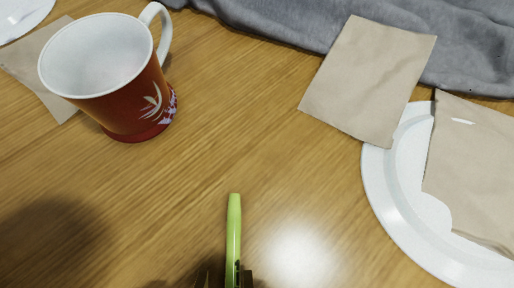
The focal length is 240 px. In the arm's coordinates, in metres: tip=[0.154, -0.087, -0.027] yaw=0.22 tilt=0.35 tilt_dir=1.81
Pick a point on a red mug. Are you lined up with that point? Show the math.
Red mug: at (116, 55)
Where the gripper would land: (226, 281)
Error right in the image ~ -0.119 m
Error up in the image ~ 0.207 m
Image right, in the arm's axes = (cos(yaw), sin(yaw)) = (cos(0.22), sin(0.22)) = (0.976, 0.218)
Image up, in the arm's axes = (-sin(yaw), cos(yaw)) = (-0.218, 0.976)
Move = error right * image right + error up * image up = -0.119 * (0.976, 0.218) + 0.207 * (-0.218, 0.976) = (-0.161, 0.176) m
Goal = tip + move = (0.154, -0.087) + (-0.161, 0.176) = (-0.007, 0.089) m
Length of the move = sqrt((-0.161)**2 + 0.176**2) = 0.239 m
Lined up (within 0.02 m)? 0.239 >= 0.02, so no
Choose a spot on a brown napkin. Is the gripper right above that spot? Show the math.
Brown napkin: at (483, 185)
Where the gripper would land: (226, 281)
Error right in the image ~ 0.239 m
Error up in the image ~ 0.078 m
Image right, in the arm's axes = (cos(yaw), sin(yaw)) = (cos(0.22), sin(0.22)) = (0.976, 0.218)
Image up, in the arm's axes = (-sin(yaw), cos(yaw)) = (-0.218, 0.976)
Move = error right * image right + error up * image up = 0.239 * (0.976, 0.218) + 0.078 * (-0.218, 0.976) = (0.216, 0.128) m
Goal = tip + move = (0.154, -0.087) + (0.216, 0.128) = (0.370, 0.041) m
Length of the move = sqrt(0.216**2 + 0.128**2) = 0.251 m
Lined up (within 0.02 m)? 0.251 >= 0.02, so no
